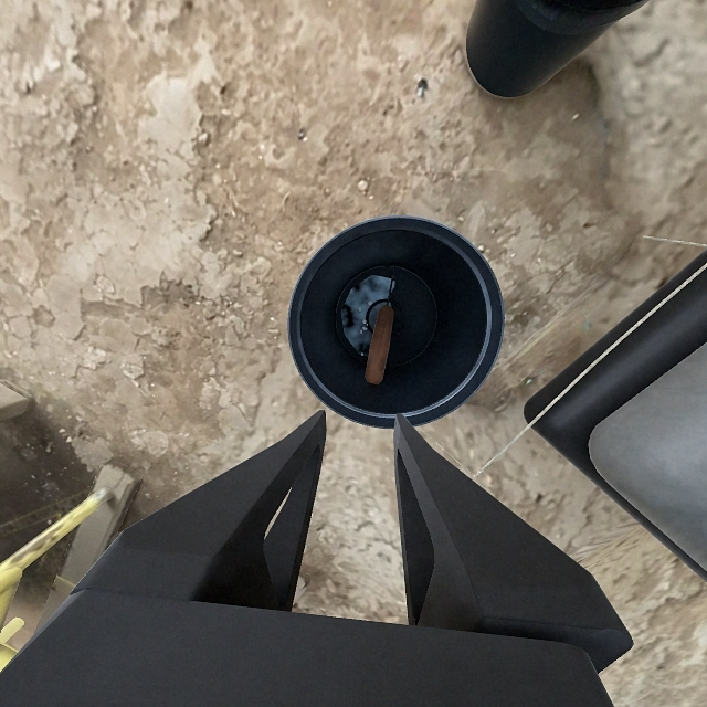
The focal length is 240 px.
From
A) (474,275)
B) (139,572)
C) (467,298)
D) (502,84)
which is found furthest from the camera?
(502,84)

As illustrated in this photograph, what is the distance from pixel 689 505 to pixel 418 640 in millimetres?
274

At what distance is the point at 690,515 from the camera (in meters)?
0.172

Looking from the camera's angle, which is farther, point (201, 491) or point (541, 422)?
point (541, 422)

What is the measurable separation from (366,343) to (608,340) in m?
0.260

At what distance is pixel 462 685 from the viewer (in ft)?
0.090

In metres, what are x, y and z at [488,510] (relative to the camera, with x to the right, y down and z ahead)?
(0.027, 0.031, 0.049)

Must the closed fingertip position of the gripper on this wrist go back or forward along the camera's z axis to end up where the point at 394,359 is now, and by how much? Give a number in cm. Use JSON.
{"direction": "forward", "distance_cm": 15.1}

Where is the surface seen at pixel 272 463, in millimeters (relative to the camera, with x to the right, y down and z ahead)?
(-21, 29, 64)

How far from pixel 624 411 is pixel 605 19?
0.305 metres

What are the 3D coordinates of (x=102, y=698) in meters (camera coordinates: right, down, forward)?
(-0.028, 0.038, 0.027)

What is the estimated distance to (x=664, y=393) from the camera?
0.653 feet

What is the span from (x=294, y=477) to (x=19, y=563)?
55.1cm

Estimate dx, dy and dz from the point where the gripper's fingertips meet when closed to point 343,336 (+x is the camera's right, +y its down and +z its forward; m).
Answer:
(-0.014, -0.050, 0.149)

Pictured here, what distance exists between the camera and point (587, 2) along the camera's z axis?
0.171 m

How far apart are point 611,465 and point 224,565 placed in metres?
0.295

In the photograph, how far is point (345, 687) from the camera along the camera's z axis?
0.027m

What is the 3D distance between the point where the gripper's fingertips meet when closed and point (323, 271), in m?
0.117

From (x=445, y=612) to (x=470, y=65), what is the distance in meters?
0.442

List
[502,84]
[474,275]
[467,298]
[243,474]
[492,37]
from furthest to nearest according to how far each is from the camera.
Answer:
[502,84] → [492,37] → [467,298] → [474,275] → [243,474]

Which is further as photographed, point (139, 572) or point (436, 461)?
point (436, 461)

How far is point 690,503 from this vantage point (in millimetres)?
169

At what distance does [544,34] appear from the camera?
20.1 centimetres

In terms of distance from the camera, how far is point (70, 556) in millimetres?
493

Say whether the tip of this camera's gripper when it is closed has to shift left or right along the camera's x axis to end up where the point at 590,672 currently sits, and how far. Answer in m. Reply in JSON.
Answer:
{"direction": "right", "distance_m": 0.024}

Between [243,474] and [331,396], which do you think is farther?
[331,396]

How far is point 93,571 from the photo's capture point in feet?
0.117
